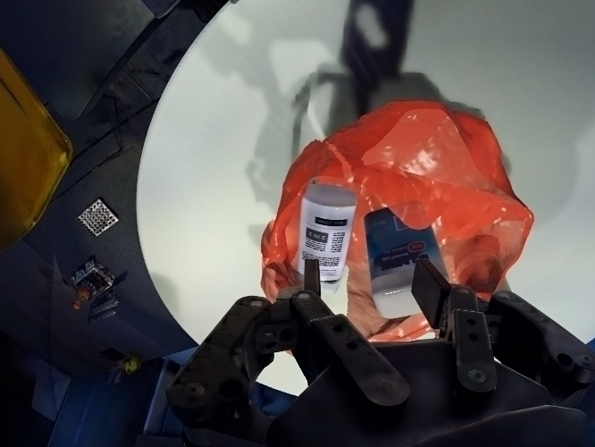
| the lattice plate @ (96, 212)-the yellow chair @ (1, 202) closer to camera | yellow chair |
| straight-line distance the lattice plate @ (96, 212) to the yellow chair @ (1, 202) (centimeters) | 102.7 |
| the spot at (326, 80) distance to camera (centimeters) | 21.3 |
| relative depth the spot at (330, 245) wrt the spot at (404, 370) (centimeters) | 18.7 |
| camera range to the spot at (347, 72) (centimeters) | 20.7 |
| distance between the spot at (113, 100) and the spot at (330, 245) (centimeters) | 147.7 |
| distant one of the spot at (196, 4), the spot at (17, 134) | spot at (17, 134) |
| the spot at (113, 100) distance from lens (centimeters) | 125.6 |
